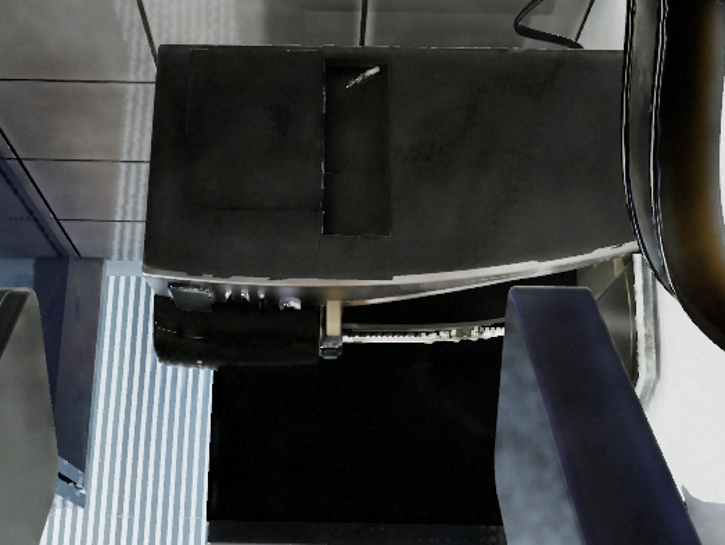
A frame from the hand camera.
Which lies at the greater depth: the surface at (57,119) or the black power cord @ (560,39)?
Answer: the surface at (57,119)
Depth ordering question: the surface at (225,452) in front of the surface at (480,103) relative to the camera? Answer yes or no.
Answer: no
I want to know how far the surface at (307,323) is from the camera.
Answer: 83.1 cm
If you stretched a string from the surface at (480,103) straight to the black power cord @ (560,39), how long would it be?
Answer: 11.4 cm
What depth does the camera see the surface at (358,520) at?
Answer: 93.5 cm
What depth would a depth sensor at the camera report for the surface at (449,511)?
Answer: 94.0 cm
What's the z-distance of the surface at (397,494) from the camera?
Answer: 94.2 cm
